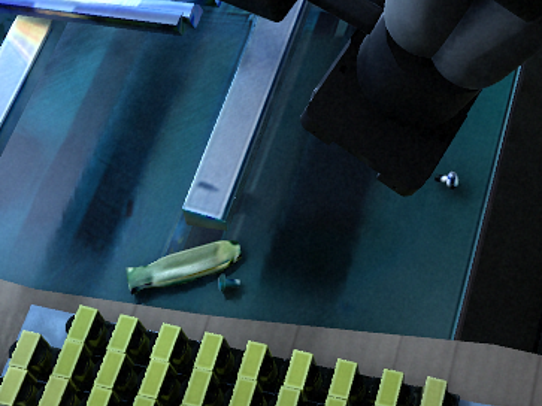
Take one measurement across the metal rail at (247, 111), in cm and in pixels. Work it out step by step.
Physical span ≈ 2.6 cm
Opposite edges: (224, 103), (268, 120)
Span in pixels = sqrt((268 - 224)^2 + (120 - 103)^2) = 47 px
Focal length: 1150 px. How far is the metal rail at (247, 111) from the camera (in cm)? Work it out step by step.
Distance = focal length * physical span / span in pixels = 1150 * 2.6 / 47 = 63.6 cm
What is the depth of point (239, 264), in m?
0.650
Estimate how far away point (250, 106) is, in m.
0.638
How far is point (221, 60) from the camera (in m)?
0.725
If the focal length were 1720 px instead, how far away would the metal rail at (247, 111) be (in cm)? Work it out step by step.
Distance = focal length * physical span / span in pixels = 1720 * 2.6 / 47 = 95.1 cm
